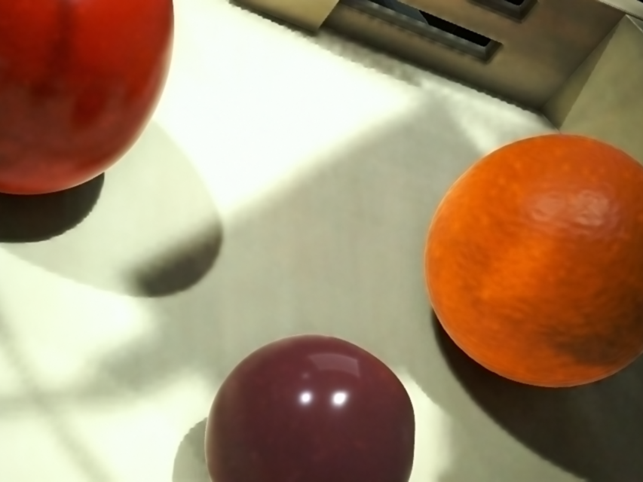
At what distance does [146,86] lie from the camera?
0.476m

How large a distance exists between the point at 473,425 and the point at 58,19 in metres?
0.168

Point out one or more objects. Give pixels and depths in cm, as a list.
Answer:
- orange (580, 288): 50.8 cm

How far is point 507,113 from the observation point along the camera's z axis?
2.094 feet

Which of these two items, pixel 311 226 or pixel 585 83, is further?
pixel 585 83

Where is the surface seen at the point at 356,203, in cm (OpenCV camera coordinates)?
(1.0, -1.1, 57.1)

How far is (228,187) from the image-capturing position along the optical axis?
54.7cm

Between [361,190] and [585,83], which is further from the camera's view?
[585,83]

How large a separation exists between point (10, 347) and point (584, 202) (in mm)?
154

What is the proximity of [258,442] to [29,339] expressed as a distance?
68mm

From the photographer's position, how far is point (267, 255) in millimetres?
537

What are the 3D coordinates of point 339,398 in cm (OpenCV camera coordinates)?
(0.4, 3.6, 44.7)

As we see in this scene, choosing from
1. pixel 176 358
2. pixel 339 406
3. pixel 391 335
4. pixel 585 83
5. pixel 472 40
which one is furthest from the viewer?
pixel 472 40

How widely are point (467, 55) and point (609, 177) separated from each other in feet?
0.403

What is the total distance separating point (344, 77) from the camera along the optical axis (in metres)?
0.605

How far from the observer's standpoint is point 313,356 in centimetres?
45.4

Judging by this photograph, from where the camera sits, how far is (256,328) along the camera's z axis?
0.518 meters

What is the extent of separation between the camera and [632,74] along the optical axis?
624 mm
